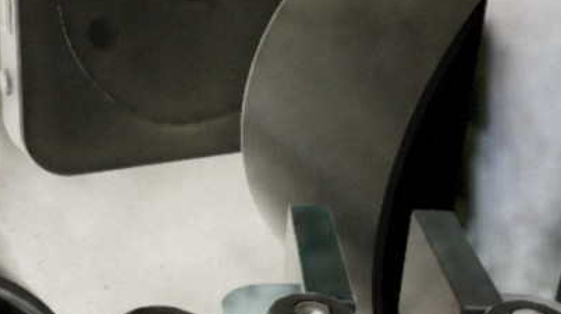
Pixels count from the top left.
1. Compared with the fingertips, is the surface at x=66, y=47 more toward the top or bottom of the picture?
top
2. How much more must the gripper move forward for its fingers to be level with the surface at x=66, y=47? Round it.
26 centimetres
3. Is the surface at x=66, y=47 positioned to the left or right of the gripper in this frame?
left
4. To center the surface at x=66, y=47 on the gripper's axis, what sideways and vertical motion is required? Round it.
9 centimetres left, then 2 centimetres down
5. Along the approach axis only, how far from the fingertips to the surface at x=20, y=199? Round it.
29 centimetres
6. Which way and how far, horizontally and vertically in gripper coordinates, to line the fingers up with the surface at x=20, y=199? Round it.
12 centimetres left, then 11 centimetres down
